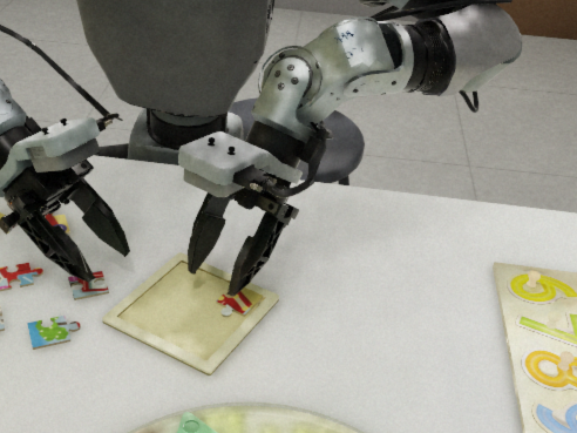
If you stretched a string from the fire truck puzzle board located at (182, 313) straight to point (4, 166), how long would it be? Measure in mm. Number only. 190
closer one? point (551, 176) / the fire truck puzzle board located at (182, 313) fire truck puzzle board located at (182, 313)
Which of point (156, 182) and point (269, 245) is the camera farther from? point (156, 182)
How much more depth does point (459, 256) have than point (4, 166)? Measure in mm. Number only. 121
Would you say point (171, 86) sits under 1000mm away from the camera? yep
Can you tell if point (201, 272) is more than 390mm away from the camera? yep
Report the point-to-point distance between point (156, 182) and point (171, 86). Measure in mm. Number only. 103
